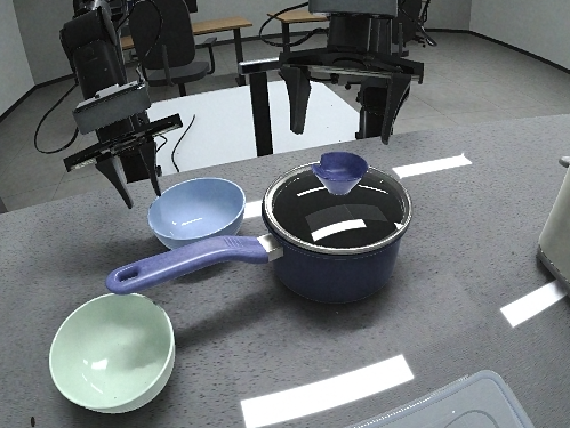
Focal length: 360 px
### What is the direct line distance between the dark blue saucepan located at <356, 272> and the spot at <428, 200> in cm? Tell me briefly.
Estimated: 24.6 cm.

### What is the Euclidean distance between the green bowl located at <104, 377> and the glass pot lid located at <307, 217> in cm? Tell me briefly.
Close to 27.3 cm.

### Compared with the dark blue saucepan located at <356, 272>, is the spot at <444, 248> farther from the camera?
Yep

### is the camera less than 30 cm away from the glass pot lid located at <307, 217>
Nope

